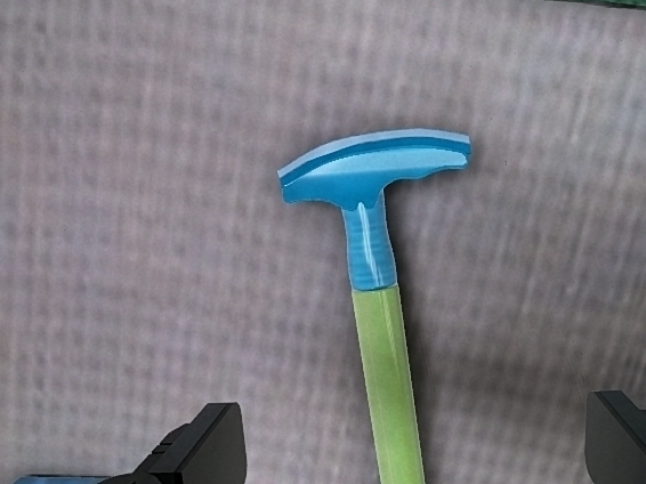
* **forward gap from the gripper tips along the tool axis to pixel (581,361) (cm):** 10
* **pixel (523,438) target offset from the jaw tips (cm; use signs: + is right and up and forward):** +5, -5, +10
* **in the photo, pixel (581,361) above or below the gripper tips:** above
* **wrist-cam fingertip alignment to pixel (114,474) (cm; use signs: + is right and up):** -14, -8
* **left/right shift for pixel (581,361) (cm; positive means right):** +7
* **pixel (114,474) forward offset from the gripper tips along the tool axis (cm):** 10
